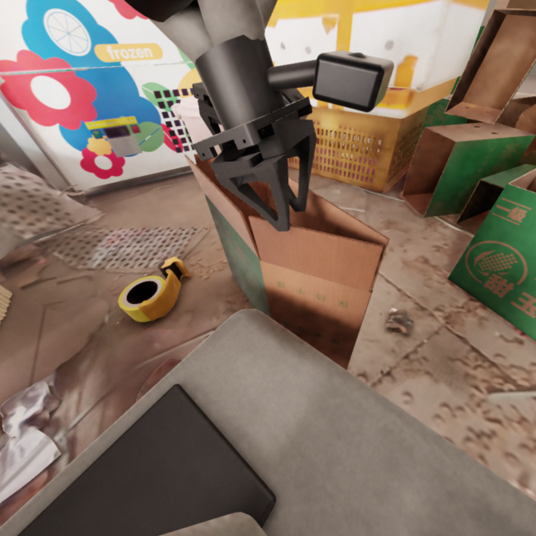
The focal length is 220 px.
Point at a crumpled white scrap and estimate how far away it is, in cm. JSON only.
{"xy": [33, 458], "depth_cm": 36.7}
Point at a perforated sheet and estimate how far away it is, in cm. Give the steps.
Location: (73, 245)
Opposite edges: (33, 244), (189, 251)
Span in the image = sqrt((189 - 33)**2 + (251 - 244)**2) = 156 px
Physical span ~ 50.0 cm
Depth = focal length * physical span / span in the image = 220 * 50.0 / 156 = 70.5 cm
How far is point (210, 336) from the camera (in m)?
0.303
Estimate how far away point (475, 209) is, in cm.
78.9
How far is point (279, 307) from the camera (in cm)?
39.0
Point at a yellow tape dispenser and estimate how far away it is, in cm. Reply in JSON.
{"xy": [149, 284], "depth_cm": 58.0}
